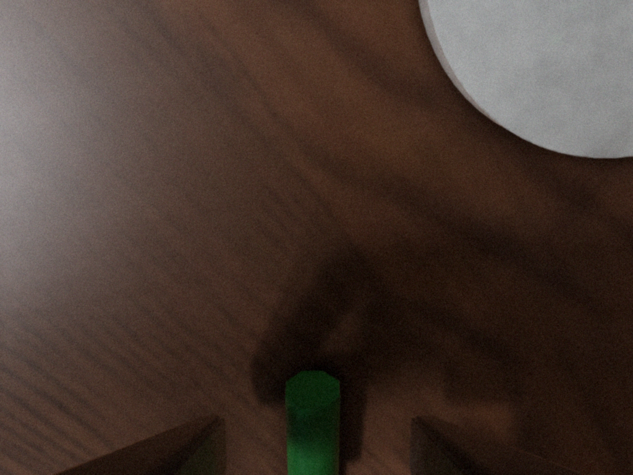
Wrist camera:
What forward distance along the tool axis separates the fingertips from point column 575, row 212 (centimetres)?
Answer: 0.6 centimetres
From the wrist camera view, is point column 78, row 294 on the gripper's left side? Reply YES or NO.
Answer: YES
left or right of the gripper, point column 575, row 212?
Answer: right
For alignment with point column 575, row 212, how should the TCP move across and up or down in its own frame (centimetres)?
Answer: 6.3 centimetres right / 5.8 centimetres up
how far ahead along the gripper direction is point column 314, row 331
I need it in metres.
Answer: 0.011 metres
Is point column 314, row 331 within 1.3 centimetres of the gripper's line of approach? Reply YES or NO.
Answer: NO
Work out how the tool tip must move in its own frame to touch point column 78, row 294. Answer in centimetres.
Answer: 6.1 centimetres left / 3.7 centimetres up / 0.8 centimetres forward
